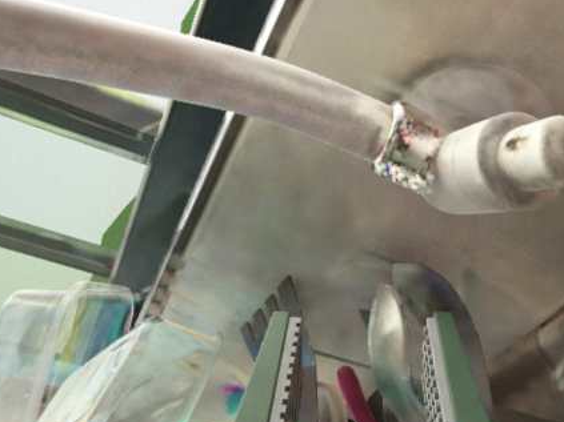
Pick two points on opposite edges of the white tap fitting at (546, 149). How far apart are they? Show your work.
Real span ≈ 1.7 cm
Edge pixels: (543, 120), (552, 188)
Apparent span = √((552 - 543)² + (188 - 120)²) = 69 px
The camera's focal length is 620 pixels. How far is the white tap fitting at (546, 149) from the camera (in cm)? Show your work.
Depth = focal length · real span / apparent span = 620 · 1.7 / 69 = 15.3 cm
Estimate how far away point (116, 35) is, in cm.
16.6
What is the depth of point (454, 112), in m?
0.224
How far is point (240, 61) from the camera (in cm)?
18.3
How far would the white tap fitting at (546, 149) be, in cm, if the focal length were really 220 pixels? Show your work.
Depth = focal length · real span / apparent span = 220 · 1.7 / 69 = 5.4 cm
